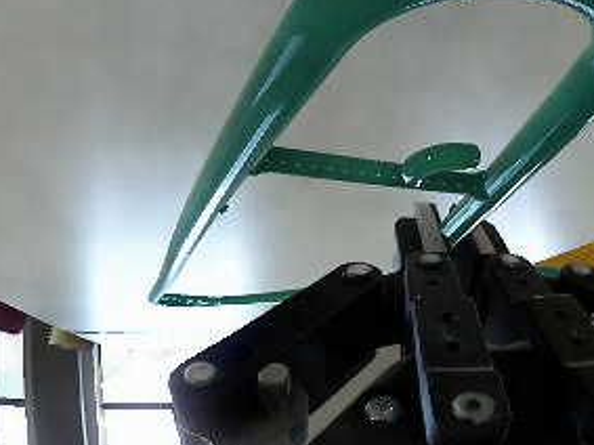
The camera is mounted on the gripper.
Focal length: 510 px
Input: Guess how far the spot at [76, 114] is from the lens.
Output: 17.2 cm
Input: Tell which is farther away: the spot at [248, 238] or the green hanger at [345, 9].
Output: the spot at [248, 238]
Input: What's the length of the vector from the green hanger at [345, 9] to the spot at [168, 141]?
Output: 16.8 cm
